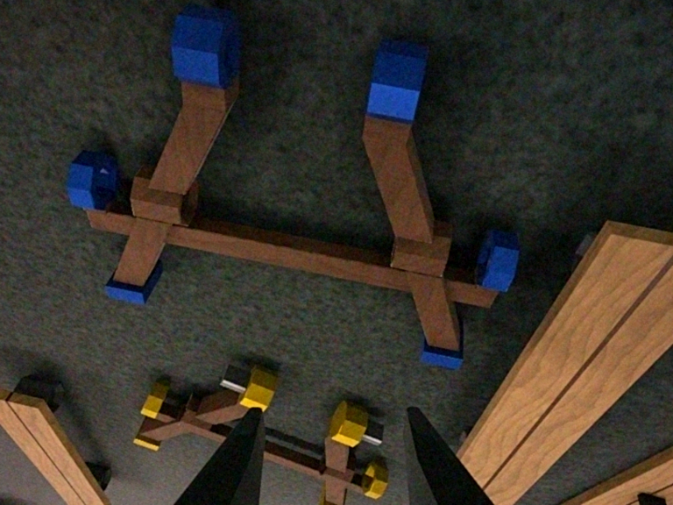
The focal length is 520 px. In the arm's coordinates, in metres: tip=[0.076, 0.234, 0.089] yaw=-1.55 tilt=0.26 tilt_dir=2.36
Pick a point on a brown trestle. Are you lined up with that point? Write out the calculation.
Brown trestle: pixel (204, 60)
Spot straight below the gripper: (365, 266)
Gap right in the picture ≈ -0.036 m
Gap up in the picture ≈ 0.062 m
Picture right, in the arm's axes = (cos(yaw), sin(yaw)) = (cos(-1.55), sin(-1.55)) = (0.021, -1.000)
Picture up, in the arm's axes = (-sin(yaw), cos(yaw)) = (1.000, 0.021)
Move = gap right · picture right + gap up · picture up = -0.036 · (0.021, -1.000) + 0.062 · (1.000, 0.021) = (0.061, 0.037) m
New position = tip + move = (0.076, 0.234) + (0.061, 0.037) = (0.137, 0.271) m
Length of the move = √(0.061² + 0.037²) = 0.071 m
Lined up (within 0.02 m)? 0.071 ≥ 0.02, so no
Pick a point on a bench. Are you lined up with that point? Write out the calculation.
Bench: pixel (74, 483)
Spot straight below the gripper: (365, 266)
Gap right in the picture ≈ -0.170 m
Gap up in the picture ≈ -0.217 m
Picture right, in the arm's axes = (cos(yaw), sin(yaw)) = (cos(-1.55), sin(-1.55)) = (0.021, -1.000)
Picture up, in the arm's axes = (-sin(yaw), cos(yaw)) = (1.000, 0.021)
Move = gap right · picture right + gap up · picture up = -0.170 · (0.021, -1.000) + (-0.217) · (1.000, 0.021) = (-0.221, 0.165) m
New position = tip + move = (0.076, 0.234) + (-0.221, 0.165) = (-0.145, 0.399) m
Length of the move = √((-0.221)² + 0.165²) = 0.276 m
Lined up (within 0.02 m)? 0.276 ≥ 0.02, so no
